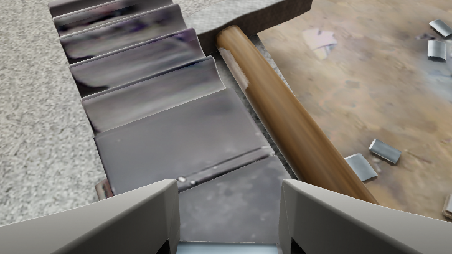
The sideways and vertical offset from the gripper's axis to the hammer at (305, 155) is 51 millimeters to the right and 52 millimeters down.
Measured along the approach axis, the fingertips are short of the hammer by 148 millimeters.
